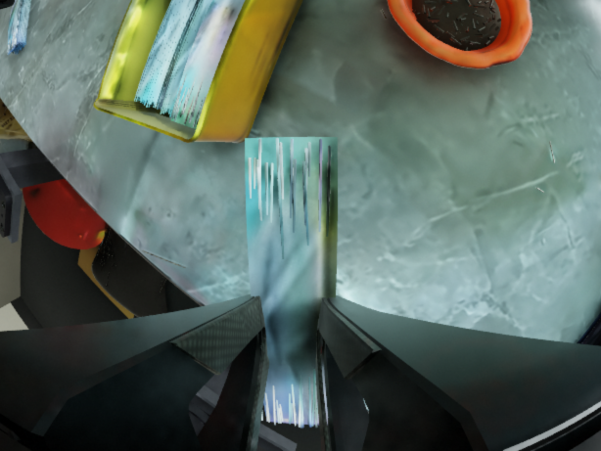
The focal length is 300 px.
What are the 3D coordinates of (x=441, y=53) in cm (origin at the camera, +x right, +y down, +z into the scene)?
(7.0, -8.5, 11.7)

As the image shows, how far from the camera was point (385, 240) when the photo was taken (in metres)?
0.17

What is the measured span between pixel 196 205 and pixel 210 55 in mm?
106

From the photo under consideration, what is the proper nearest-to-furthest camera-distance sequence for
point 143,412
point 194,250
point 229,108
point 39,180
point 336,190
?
point 143,412
point 336,190
point 229,108
point 194,250
point 39,180

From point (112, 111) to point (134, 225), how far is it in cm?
11.0

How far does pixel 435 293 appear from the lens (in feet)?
0.58

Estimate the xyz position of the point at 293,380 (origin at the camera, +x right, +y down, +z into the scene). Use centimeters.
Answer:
(-0.2, 5.1, 8.8)

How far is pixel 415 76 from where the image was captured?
0.15m

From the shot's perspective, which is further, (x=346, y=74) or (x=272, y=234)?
(x=346, y=74)

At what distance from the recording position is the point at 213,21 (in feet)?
0.37

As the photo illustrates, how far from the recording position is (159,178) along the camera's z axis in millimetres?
197

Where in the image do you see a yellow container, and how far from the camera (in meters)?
(223, 100), 0.126 meters

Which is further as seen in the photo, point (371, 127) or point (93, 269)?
point (93, 269)

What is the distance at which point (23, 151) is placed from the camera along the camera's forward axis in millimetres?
305

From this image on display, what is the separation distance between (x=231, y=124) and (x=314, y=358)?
119mm

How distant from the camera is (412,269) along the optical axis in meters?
0.18

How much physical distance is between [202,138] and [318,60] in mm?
86

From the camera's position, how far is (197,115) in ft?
0.42
